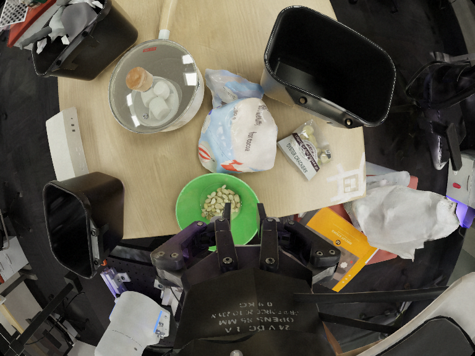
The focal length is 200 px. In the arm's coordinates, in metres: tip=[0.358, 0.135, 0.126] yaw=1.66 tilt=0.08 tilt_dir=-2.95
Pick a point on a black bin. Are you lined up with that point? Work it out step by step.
Black bin: pixel (312, 66)
Where the gripper would land: (242, 181)
Offset right in the image ≈ 0.142 m
Offset up in the image ≈ 0.226 m
Image right, in the arm's axes = (cos(yaw), sin(yaw)) = (cos(1.66), sin(1.66)) = (-0.089, 0.996)
Image up, in the arm's axes = (-sin(yaw), cos(yaw)) = (-0.996, -0.089)
Move = offset right * image right + offset up * image up = 0.142 * (-0.089, 0.996) + 0.226 * (-0.996, -0.089) = (-0.238, 0.121) m
New position = tip + move = (0.358, 0.135) + (-0.238, 0.121) = (0.120, 0.256) m
Distance to move = sqrt((-0.238)^2 + 0.121^2) = 0.267 m
Lined up (within 0.02 m)? 0.267 >= 0.02, so no
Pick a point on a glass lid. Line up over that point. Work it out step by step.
Glass lid: pixel (143, 94)
Where the gripper would land: (242, 181)
Offset right in the image ≈ -0.158 m
Offset up in the image ≈ 0.151 m
Image right, in the arm's axes = (cos(yaw), sin(yaw)) = (cos(1.66), sin(1.66)) = (-0.089, 0.996)
Image up, in the arm's axes = (-sin(yaw), cos(yaw)) = (-0.996, -0.089)
Move = offset right * image right + offset up * image up = -0.158 * (-0.089, 0.996) + 0.151 * (-0.996, -0.089) = (-0.136, -0.171) m
New position = tip + move = (0.358, 0.135) + (-0.136, -0.171) = (0.222, -0.036) m
Distance to move = sqrt((-0.136)^2 + (-0.171)^2) = 0.218 m
Lined up to begin with (within 0.02 m)? 0.218 >= 0.02, so no
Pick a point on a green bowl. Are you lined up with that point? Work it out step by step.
Green bowl: pixel (245, 227)
Where the gripper would land: (242, 181)
Offset right in the image ≈ 0.009 m
Offset up in the image ≈ -0.102 m
Image right, in the arm's axes = (cos(yaw), sin(yaw)) = (cos(1.66), sin(1.66)) = (-0.089, 0.996)
Image up, in the arm's axes = (-sin(yaw), cos(yaw)) = (-0.996, -0.089)
Move = offset right * image right + offset up * image up = 0.009 * (-0.089, 0.996) + (-0.102) * (-0.996, -0.089) = (0.101, 0.018) m
New position = tip + move = (0.358, 0.135) + (0.101, 0.018) = (0.459, 0.153) m
Distance to move = sqrt(0.101^2 + 0.018^2) = 0.103 m
Lined up (within 0.02 m)? 0.103 >= 0.02, so no
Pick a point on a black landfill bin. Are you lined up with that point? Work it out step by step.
Black landfill bin: pixel (82, 241)
Where the gripper would land: (242, 181)
Offset right in the image ≈ -0.384 m
Offset up in the image ≈ -0.152 m
Image right, in the arm's axes = (cos(yaw), sin(yaw)) = (cos(1.66), sin(1.66)) = (-0.089, 0.996)
Image up, in the arm's axes = (-sin(yaw), cos(yaw)) = (-0.996, -0.089)
Move = offset right * image right + offset up * image up = -0.384 * (-0.089, 0.996) + (-0.152) * (-0.996, -0.089) = (0.186, -0.369) m
New position = tip + move = (0.358, 0.135) + (0.186, -0.369) = (0.544, -0.234) m
Distance to move = sqrt(0.186^2 + (-0.369)^2) = 0.413 m
Lined up (within 0.02 m)? 0.413 >= 0.02, so no
